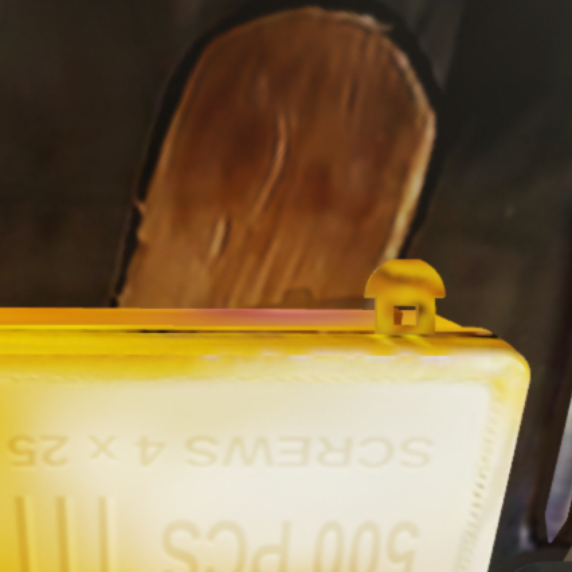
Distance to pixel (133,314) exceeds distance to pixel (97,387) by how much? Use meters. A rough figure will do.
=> around 0.04 m
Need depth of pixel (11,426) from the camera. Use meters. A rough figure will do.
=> around 0.16 m
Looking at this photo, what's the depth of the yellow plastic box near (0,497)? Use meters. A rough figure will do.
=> around 0.17 m
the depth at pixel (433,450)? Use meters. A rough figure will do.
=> around 0.18 m
